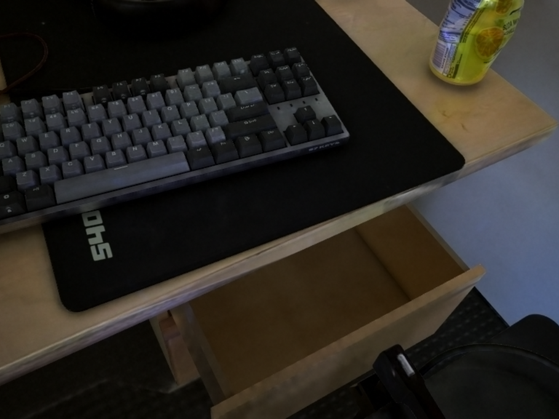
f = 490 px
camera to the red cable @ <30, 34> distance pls 22.3 inches
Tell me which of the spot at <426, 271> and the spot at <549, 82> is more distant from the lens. the spot at <549, 82>
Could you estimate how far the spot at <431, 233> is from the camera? 27.8 inches
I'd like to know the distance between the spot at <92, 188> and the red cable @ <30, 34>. 11.1 inches
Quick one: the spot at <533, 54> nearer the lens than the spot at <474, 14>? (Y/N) N
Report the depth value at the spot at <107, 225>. 16.5 inches
